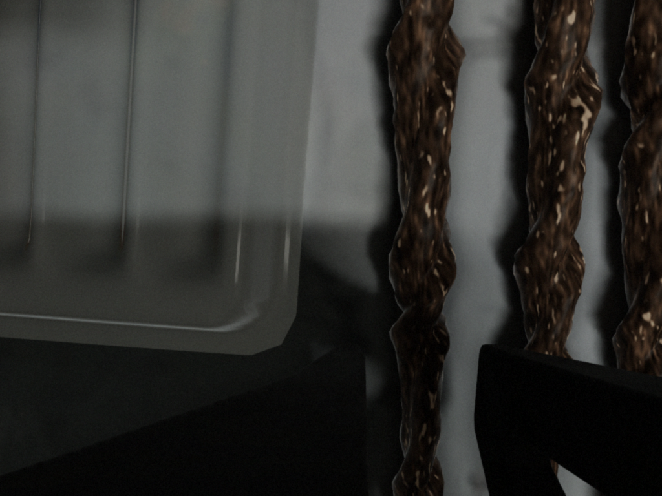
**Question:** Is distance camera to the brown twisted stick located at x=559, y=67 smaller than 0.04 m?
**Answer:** nope

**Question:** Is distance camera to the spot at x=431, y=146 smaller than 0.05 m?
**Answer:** nope

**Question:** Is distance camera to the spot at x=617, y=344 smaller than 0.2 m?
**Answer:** yep

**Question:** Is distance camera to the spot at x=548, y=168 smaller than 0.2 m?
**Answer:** yep

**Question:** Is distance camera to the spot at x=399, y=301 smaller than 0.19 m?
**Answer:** yep

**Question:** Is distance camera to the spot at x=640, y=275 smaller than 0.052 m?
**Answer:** nope

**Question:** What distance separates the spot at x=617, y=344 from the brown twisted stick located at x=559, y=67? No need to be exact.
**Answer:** 0.05 m

